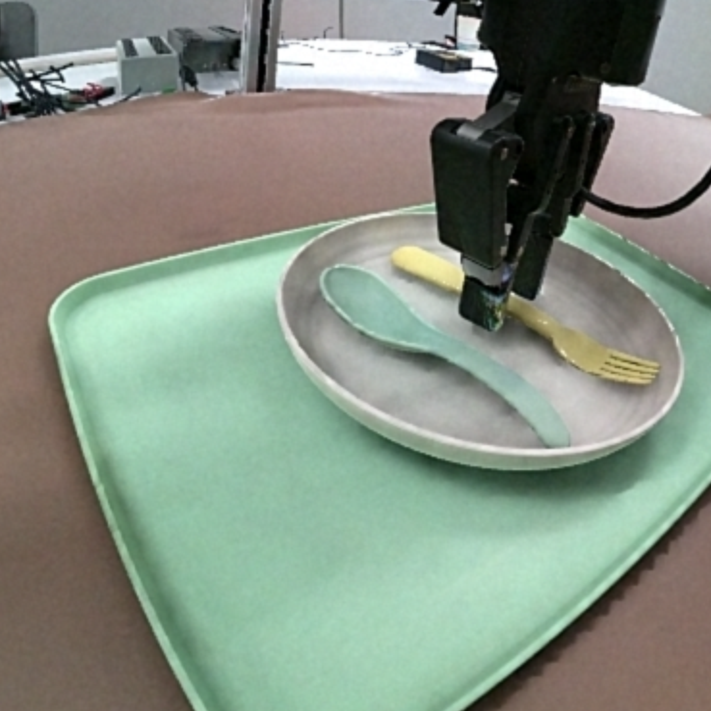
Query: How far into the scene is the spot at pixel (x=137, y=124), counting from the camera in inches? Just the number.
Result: 22.2
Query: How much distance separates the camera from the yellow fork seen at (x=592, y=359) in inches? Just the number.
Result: 10.3
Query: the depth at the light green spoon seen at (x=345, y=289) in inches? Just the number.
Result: 11.2
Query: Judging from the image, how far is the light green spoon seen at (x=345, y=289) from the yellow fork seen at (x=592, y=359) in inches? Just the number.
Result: 5.1
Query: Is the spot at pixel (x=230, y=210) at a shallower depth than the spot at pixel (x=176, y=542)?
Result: no
